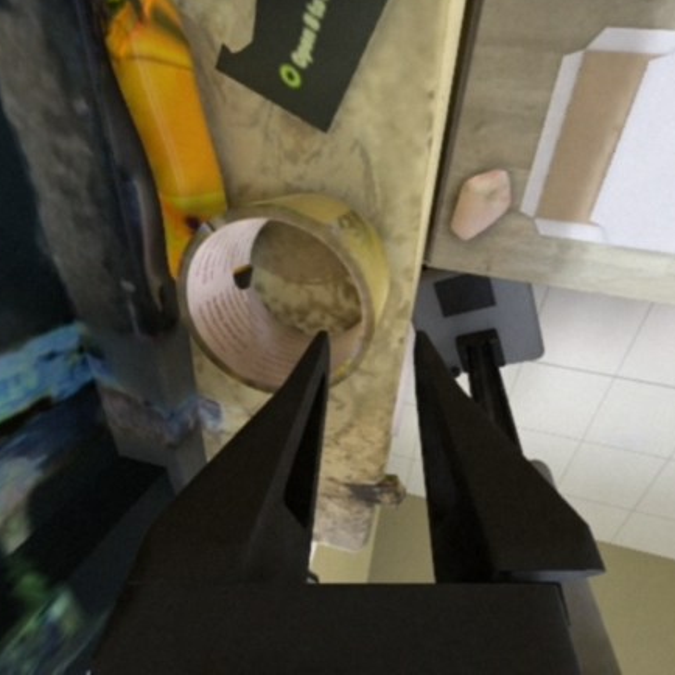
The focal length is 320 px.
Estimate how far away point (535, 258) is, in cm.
51.8
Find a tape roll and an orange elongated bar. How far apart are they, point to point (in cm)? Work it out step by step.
Tape roll: pixel (204, 265), depth: about 14.0 cm
Orange elongated bar: pixel (157, 75), depth: about 12.7 cm
Offset in the image plane: about 7.5 cm
Depth offset = 14.0 - 12.7 = 1.3 cm
Straight-line distance = sqrt(offset in the image plane^2 + depth offset^2) = sqrt(7.5^2 + 1.3^2) = 7.6 cm
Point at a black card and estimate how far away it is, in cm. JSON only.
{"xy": [330, 25], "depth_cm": 13.2}
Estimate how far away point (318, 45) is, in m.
0.136
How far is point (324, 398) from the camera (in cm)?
11.6
